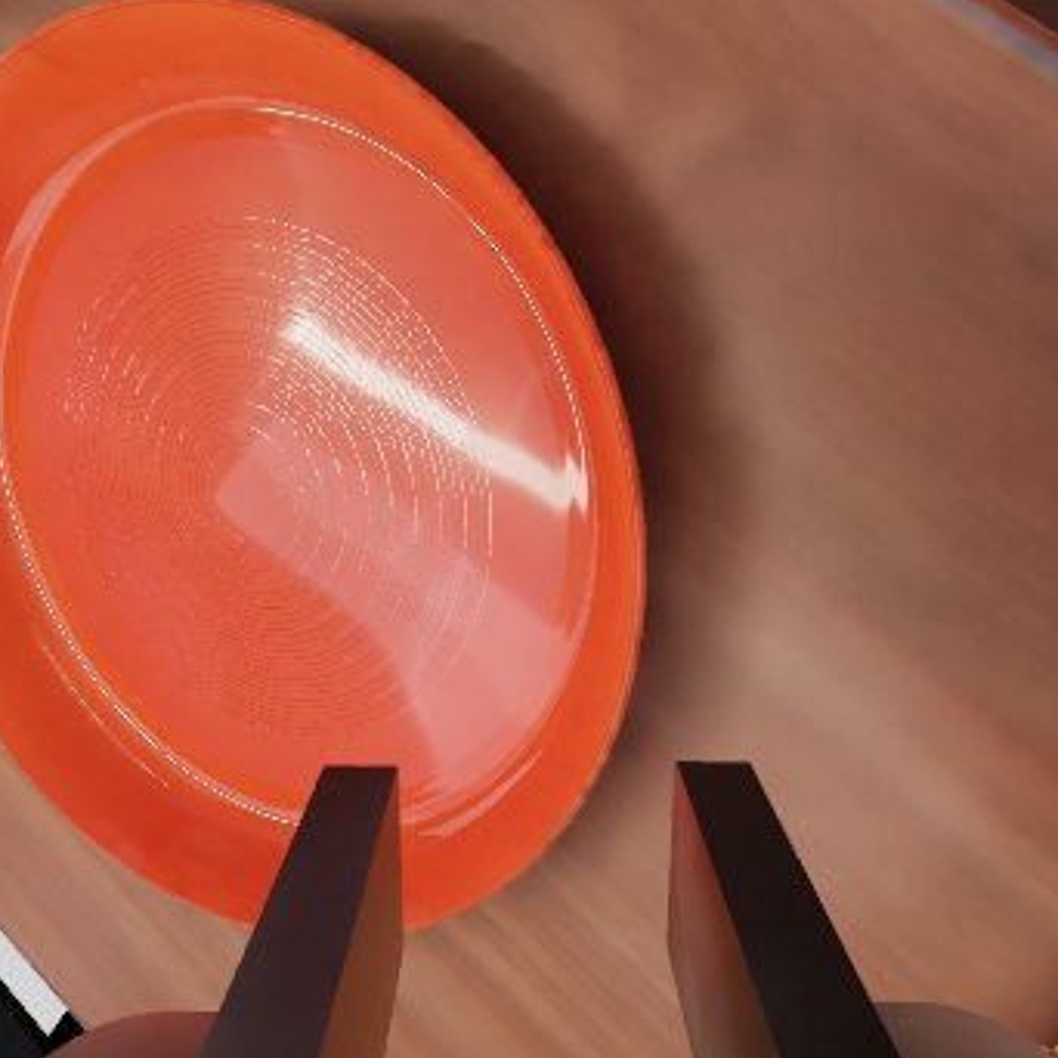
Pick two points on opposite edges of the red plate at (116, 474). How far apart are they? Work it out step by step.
Actual size ~ 18.3 cm
Edges: (41, 27), (479, 902)
Size in the image = sqrt((479 - 41)**2 + (902 - 27)**2) = 979 px
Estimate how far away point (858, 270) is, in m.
0.124
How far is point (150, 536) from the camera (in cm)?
19.1
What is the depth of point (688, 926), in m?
0.072
